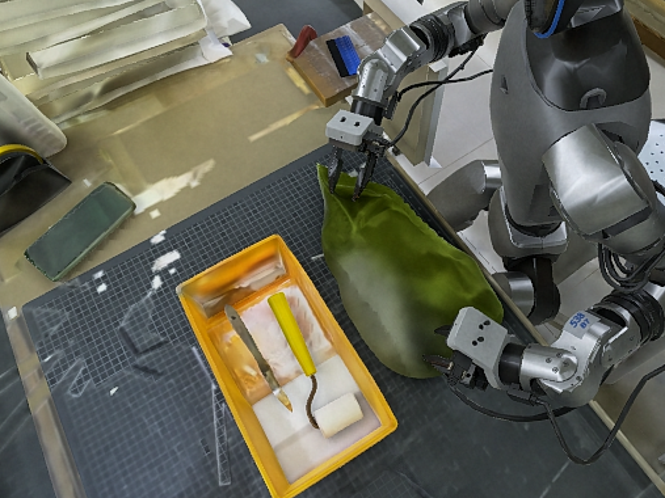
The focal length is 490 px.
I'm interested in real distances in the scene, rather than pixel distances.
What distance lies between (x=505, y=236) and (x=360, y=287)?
272 mm

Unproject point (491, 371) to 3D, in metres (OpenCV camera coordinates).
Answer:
(0.173, 0.134, 0.524)

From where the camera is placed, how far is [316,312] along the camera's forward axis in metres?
0.663

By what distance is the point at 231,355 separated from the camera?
0.647 meters

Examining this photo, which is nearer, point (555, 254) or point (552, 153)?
point (552, 153)

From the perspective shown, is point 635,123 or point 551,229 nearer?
point 635,123

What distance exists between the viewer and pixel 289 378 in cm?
64.2

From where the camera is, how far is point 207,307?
704 mm

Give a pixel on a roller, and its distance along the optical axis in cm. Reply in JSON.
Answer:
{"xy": [329, 414], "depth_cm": 59.9}

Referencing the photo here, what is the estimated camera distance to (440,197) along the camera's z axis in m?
0.964

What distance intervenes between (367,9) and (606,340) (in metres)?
0.786

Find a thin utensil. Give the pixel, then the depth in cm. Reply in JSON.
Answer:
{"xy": [273, 385], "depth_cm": 62.6}

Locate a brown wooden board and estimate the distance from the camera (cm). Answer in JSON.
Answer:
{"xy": [323, 79], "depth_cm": 86.7}

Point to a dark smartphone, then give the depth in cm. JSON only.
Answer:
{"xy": [92, 218], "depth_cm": 77.7}

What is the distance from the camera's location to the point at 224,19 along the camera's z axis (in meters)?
1.025

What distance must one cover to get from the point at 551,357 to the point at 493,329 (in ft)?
0.212

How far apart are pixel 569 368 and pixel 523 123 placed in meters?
0.255

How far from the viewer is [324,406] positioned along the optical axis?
61.3 centimetres

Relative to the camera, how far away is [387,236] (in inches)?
27.88

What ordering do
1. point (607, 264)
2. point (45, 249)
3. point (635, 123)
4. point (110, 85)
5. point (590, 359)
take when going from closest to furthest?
point (635, 123), point (590, 359), point (607, 264), point (45, 249), point (110, 85)

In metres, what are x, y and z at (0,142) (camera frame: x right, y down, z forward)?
(-0.512, -0.165, 0.788)
